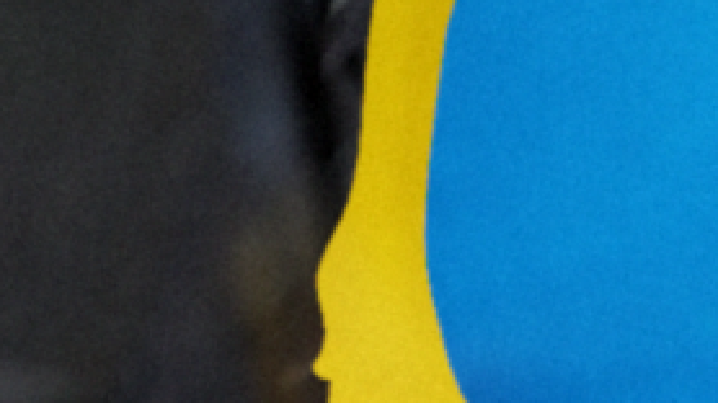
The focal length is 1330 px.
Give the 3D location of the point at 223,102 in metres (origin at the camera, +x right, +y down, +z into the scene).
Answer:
(-0.015, -0.011, 0.151)

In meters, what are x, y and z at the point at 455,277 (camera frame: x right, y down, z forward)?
(0.013, 0.010, 0.176)

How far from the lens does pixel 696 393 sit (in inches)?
7.52

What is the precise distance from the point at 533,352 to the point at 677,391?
0.022m

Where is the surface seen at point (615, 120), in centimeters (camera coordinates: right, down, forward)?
(3.1, -1.0, 16.4)

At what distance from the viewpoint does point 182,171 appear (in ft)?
0.498

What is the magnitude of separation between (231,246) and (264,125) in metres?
0.015

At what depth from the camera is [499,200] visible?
0.171 m

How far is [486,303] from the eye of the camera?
0.179 metres

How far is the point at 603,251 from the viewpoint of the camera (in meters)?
0.174

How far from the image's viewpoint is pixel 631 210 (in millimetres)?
170

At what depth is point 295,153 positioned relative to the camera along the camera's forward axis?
160mm

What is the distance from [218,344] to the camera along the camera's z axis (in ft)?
0.540

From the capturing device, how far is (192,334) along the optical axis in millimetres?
160
